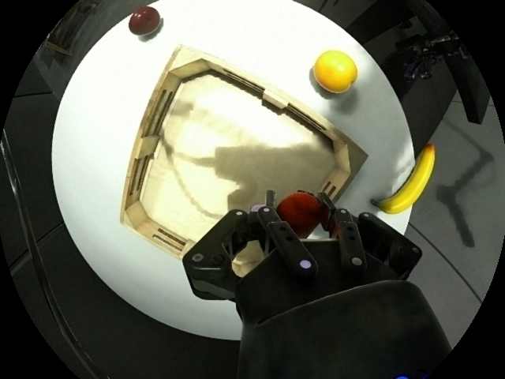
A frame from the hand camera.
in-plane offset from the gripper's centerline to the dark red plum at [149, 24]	left by 7.9 in, up by 9.7 in
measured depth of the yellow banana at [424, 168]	8.4 in
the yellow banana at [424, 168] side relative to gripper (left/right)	right
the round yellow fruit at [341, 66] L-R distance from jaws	right by 2.3 in
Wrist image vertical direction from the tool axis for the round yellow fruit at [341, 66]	up
